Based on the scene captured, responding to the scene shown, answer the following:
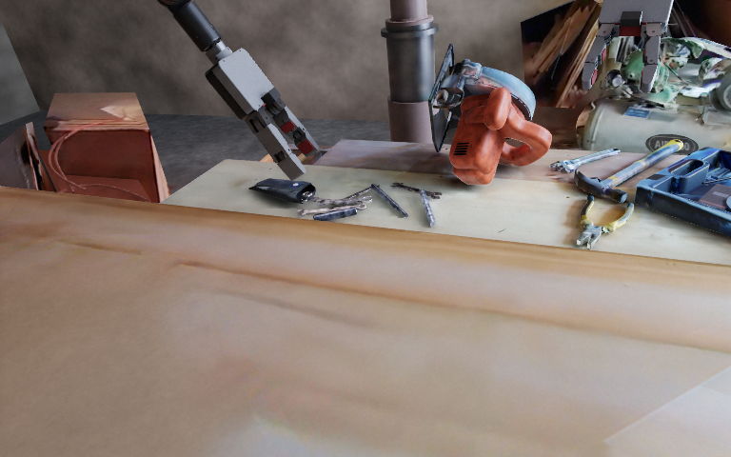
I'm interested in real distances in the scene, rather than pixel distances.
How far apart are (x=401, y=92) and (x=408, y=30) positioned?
0.17 meters

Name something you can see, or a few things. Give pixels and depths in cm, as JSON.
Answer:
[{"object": "silver adjustable wrench", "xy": [574, 165], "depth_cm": 112.9}, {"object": "dark blue tool pouch", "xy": [292, 188], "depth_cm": 111.6}, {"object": "dark blue open tool case", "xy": [667, 185], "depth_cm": 96.5}, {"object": "orange circular saw", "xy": [497, 106], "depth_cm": 95.5}, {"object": "pliers", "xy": [590, 233], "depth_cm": 87.2}]

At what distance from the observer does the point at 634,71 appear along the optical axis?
81.90 inches

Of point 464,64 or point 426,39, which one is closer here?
point 464,64

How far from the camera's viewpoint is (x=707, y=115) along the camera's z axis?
2.15 meters

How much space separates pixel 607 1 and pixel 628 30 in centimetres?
9.1

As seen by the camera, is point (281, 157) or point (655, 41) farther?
point (655, 41)

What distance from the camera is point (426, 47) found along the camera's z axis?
1.39 m

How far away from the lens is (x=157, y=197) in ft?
8.65

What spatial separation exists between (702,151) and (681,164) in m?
0.09

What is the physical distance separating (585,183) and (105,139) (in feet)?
7.79

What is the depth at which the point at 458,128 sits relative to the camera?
1066 mm

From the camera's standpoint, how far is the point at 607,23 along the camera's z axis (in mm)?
1166

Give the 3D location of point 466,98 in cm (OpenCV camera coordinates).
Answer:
(21.7, -27.8, 106.6)

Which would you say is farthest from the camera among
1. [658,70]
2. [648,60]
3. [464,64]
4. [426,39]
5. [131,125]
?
[131,125]

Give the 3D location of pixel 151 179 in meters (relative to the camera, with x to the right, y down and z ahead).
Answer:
(-1.108, -0.254, 2.583)

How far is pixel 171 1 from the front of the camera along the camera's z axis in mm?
908

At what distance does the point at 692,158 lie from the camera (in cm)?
102.1
